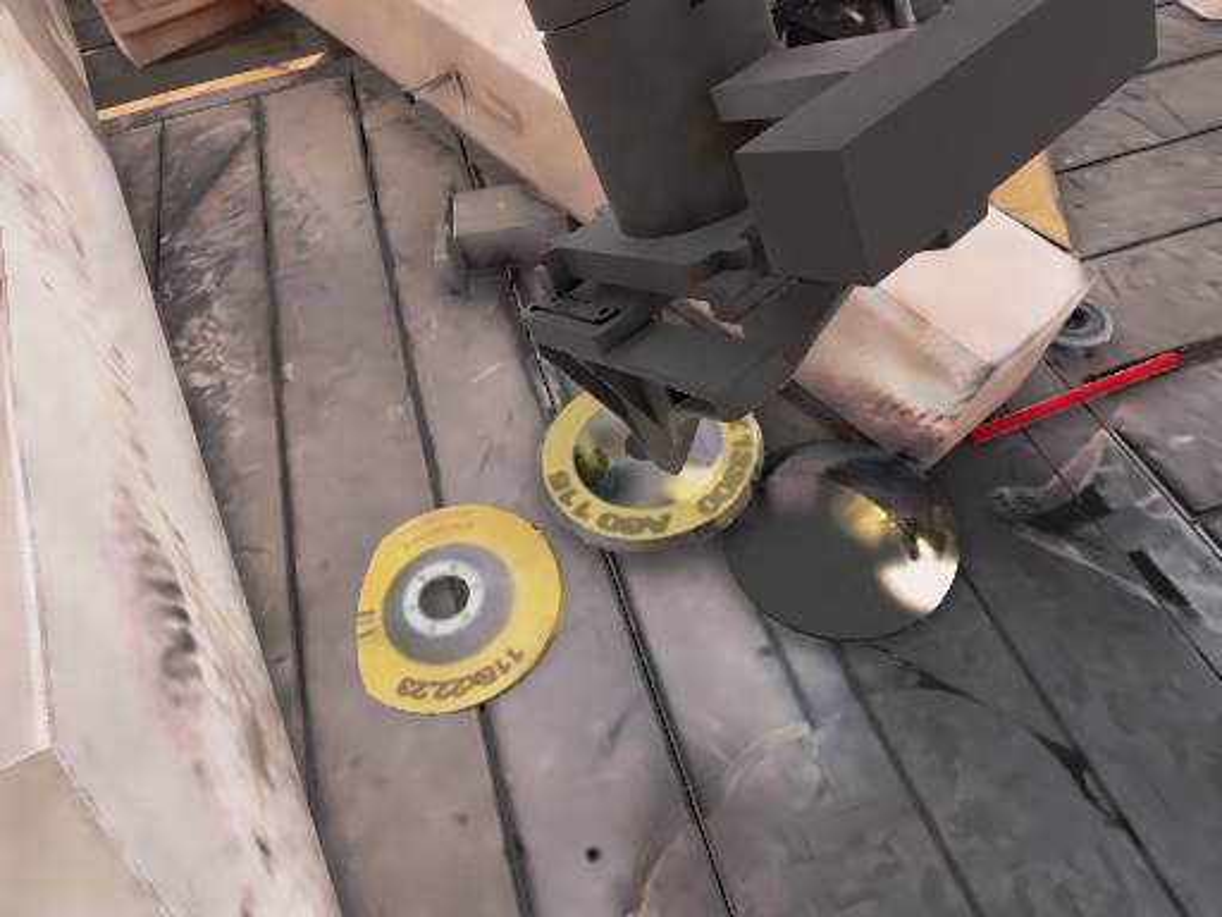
Query: Q: distance between the red pencil @ (1056, 407) and the shiny grey disc @ (889, 559)?
Result: Looks like 0.121 metres.
Query: Determine whether the yellow sanding disc @ (497, 655) is wider than 0.05 metres.
Result: Yes
Query: Where along the depth axis is the yellow sanding disc @ (497, 655), counting from the camera?
Result: The camera is 0.355 metres from the yellow sanding disc @ (497, 655).
Query: Distance of the shiny grey disc @ (889, 559) from the lens?
Result: The camera is 0.359 metres from the shiny grey disc @ (889, 559).
